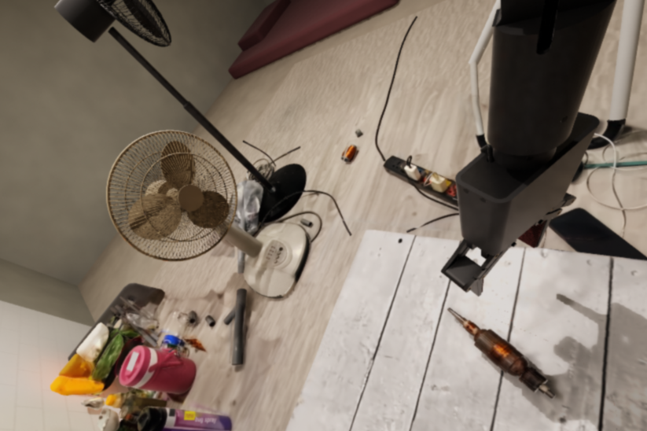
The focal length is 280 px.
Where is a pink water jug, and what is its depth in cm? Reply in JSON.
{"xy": [159, 362], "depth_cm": 101.3}
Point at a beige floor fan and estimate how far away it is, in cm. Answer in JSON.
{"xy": [286, 258], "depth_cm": 111.7}
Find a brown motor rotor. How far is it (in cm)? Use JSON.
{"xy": [497, 346], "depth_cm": 37.9}
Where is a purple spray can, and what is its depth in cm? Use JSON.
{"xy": [196, 423], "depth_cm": 81.3}
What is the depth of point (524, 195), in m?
0.207
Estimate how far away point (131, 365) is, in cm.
100.4
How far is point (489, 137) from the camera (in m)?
0.203
